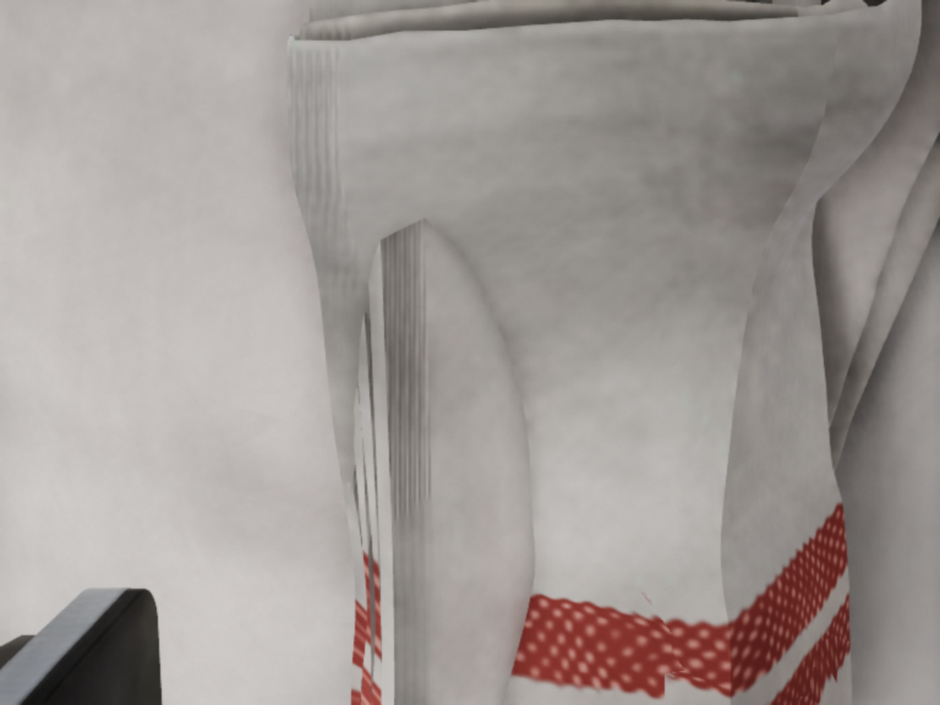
Which is closer to the gripper's fingertips, the point at 823,393 or the point at 132,487?
The point at 823,393
The point at 787,585, left of the hand or right of it?
Right
In gripper-forward terms, how far away is the point at 787,585 from the tips? [cm]
0.5 centimeters
